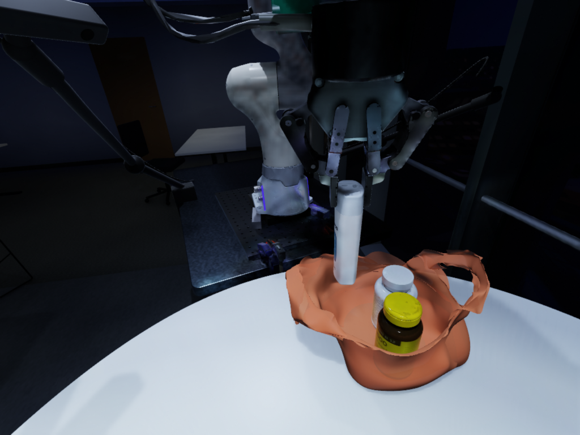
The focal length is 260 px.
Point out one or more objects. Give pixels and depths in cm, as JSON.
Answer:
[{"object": "slim white container", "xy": [344, 261], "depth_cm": 30.2}]

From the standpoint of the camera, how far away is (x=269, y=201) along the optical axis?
76.1cm

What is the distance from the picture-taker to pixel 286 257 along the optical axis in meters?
0.667

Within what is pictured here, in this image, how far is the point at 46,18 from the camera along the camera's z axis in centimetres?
28.3

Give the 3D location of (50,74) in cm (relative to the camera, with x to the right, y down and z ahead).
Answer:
(-29.9, -17.9, 33.1)

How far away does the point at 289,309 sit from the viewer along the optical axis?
0.443m

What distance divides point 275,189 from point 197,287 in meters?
0.324

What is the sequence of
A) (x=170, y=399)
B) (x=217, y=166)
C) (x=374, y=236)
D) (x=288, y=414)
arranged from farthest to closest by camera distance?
(x=217, y=166) > (x=374, y=236) > (x=170, y=399) > (x=288, y=414)

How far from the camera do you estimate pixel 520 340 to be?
364mm

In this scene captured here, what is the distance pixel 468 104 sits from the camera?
28.29 inches

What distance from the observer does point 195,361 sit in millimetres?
375

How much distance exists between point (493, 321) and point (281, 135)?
560mm

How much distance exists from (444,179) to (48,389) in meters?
2.335

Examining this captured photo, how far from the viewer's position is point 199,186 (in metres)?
1.129

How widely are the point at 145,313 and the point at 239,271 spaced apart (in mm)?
1591

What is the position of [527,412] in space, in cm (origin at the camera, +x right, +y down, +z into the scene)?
(26.0, 21.4, 29.1)

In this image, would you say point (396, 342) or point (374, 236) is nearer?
point (396, 342)

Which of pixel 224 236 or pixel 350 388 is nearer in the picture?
pixel 350 388
